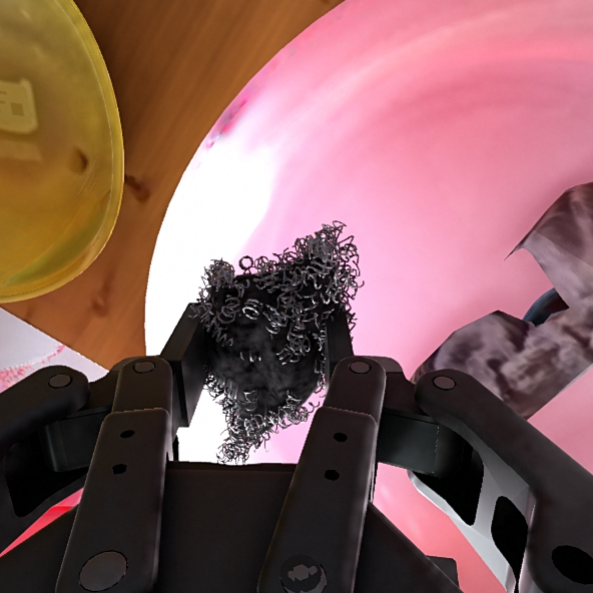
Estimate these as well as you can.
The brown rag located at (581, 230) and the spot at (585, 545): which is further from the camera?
the brown rag located at (581, 230)
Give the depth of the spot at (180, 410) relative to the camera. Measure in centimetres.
approximately 13.2 cm
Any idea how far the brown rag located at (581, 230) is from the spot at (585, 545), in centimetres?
approximately 21.9 cm
